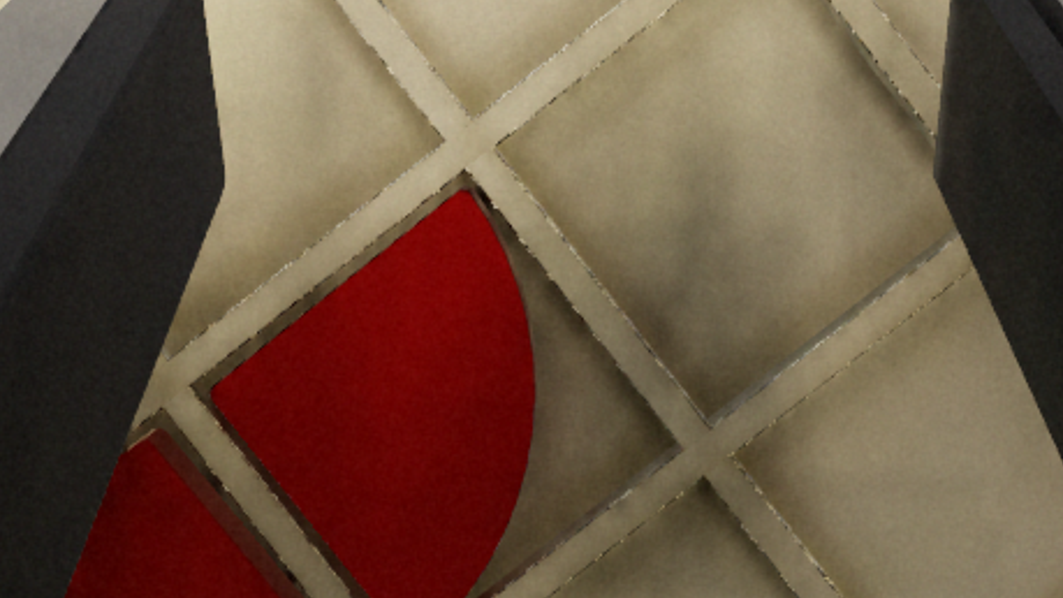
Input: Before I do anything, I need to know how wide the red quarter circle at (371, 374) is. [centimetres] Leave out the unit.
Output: 2.1
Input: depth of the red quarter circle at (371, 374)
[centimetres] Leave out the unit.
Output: 11.8
